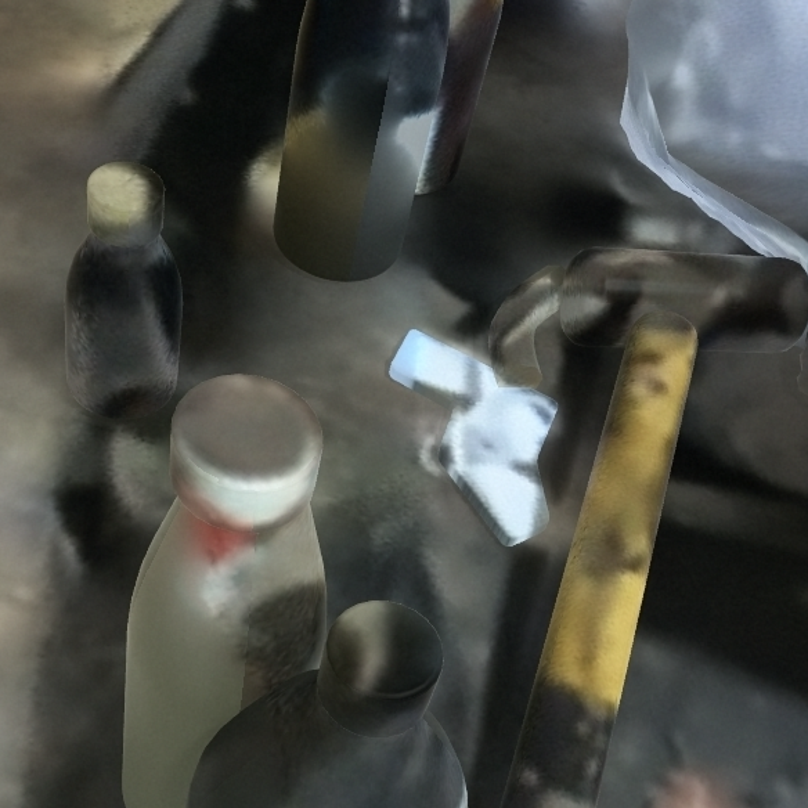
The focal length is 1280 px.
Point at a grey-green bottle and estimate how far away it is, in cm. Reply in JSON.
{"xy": [259, 626], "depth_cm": 27.8}
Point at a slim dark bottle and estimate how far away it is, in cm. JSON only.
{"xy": [104, 287], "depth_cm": 41.8}
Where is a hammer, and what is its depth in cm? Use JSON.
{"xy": [609, 299], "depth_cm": 49.5}
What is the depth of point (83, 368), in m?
0.446
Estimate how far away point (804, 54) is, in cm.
45.7
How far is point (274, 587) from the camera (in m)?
0.273
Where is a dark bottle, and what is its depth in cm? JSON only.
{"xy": [365, 108], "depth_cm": 45.8}
